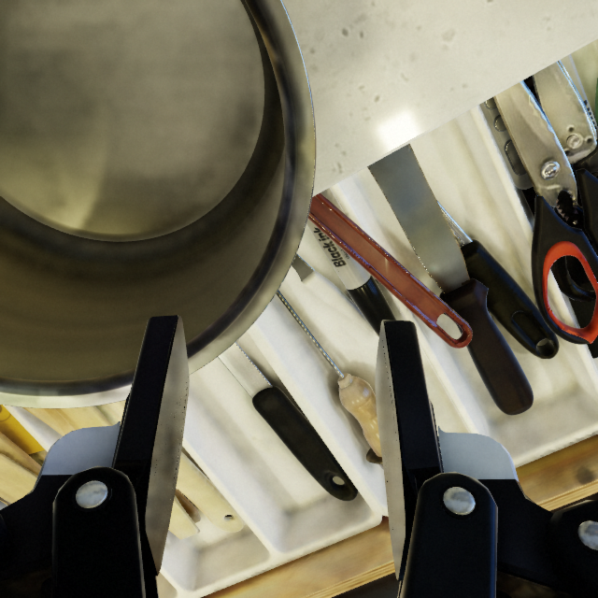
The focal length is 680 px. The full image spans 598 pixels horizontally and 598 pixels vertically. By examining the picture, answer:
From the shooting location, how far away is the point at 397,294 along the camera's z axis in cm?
43.6

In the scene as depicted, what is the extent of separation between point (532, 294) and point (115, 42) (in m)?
0.346

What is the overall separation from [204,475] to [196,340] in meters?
0.367

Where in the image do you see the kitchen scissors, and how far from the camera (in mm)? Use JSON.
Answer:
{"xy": [536, 128], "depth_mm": 393}

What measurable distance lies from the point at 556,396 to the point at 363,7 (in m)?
0.374

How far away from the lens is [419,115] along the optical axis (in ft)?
0.936

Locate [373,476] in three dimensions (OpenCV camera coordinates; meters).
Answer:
(0.059, 0.141, 0.541)

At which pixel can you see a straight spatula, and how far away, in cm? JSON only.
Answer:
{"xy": [436, 238], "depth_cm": 43.9}

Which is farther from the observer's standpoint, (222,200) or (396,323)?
(222,200)

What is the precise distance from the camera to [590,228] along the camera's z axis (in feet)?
1.377

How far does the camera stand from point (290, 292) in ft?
1.626

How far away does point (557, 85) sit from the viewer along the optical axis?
15.26 inches

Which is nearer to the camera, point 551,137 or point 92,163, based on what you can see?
point 92,163

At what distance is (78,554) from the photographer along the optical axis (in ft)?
0.309

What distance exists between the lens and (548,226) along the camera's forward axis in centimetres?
41.6

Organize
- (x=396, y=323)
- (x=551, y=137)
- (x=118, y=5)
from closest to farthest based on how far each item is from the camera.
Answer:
(x=396, y=323), (x=118, y=5), (x=551, y=137)

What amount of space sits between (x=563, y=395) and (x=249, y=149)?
363 millimetres

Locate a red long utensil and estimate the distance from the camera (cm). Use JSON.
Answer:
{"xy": [389, 274], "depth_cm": 43.3}

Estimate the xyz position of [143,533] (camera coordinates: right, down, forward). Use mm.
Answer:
(-24, 36, 105)

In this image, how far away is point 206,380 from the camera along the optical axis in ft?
1.744
